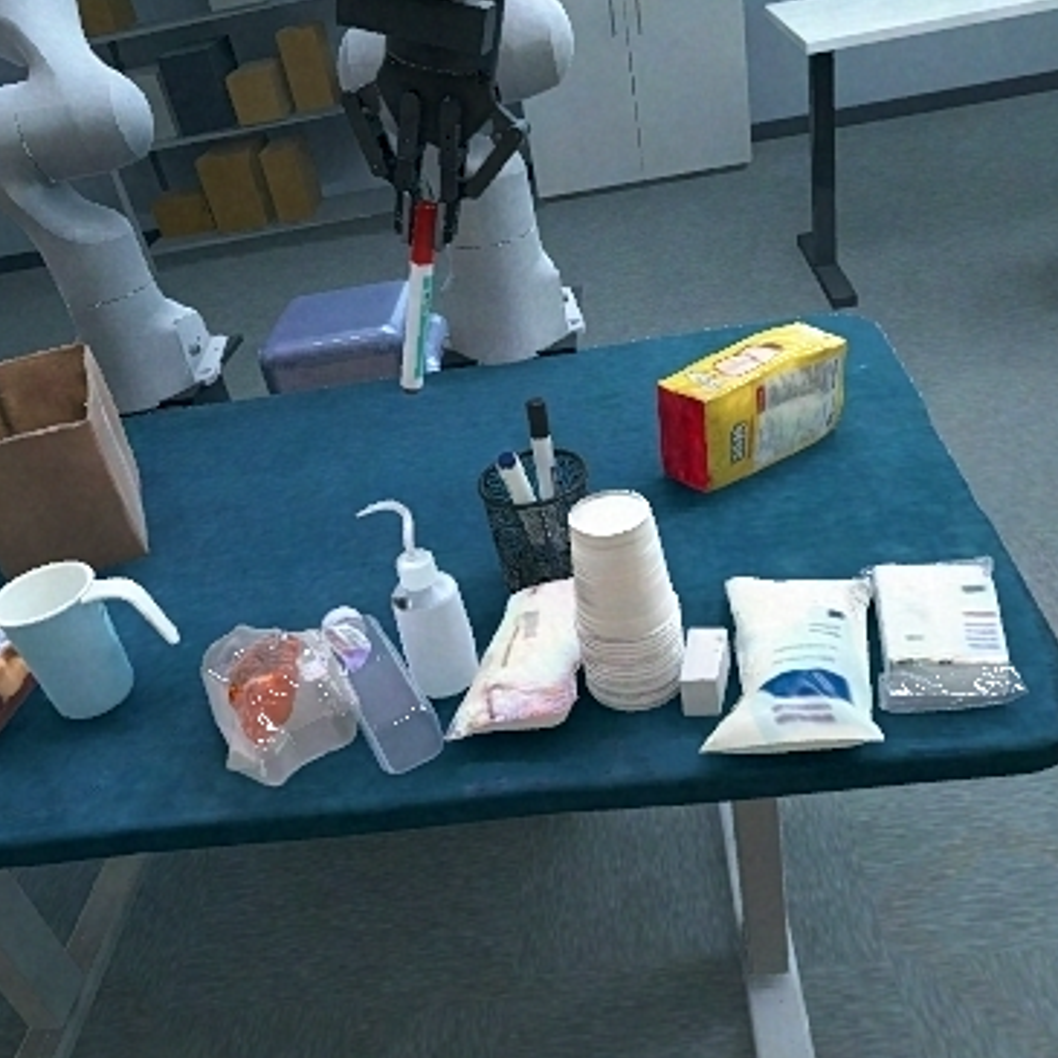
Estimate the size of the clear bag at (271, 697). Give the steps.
Actual size: about 9.7 cm
Opposite edges: (219, 727), (338, 660)
Size in pixels = sqrt((338 - 219)^2 + (727 - 660)^2) = 137 px
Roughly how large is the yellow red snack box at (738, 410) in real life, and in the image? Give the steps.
Actual size: about 18.5 cm
Opposite edges: (661, 447), (843, 361)
Size in pixels = sqrt((843 - 661)^2 + (447 - 361)^2) = 201 px
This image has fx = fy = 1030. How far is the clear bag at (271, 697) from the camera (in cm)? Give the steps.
Depth = focal length * actual size / size in pixels = 1030 * 9.7 / 137 = 72.9 cm
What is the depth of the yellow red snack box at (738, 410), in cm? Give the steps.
Depth = focal length * actual size / size in pixels = 1030 * 18.5 / 201 = 94.8 cm
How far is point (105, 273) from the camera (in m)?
1.255
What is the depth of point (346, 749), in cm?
74.5
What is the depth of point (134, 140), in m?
1.184
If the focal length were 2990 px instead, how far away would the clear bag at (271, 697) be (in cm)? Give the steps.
Depth = focal length * actual size / size in pixels = 2990 * 9.7 / 137 = 211.7 cm
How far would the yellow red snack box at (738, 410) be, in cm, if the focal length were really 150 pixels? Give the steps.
Depth = focal length * actual size / size in pixels = 150 * 18.5 / 201 = 13.8 cm
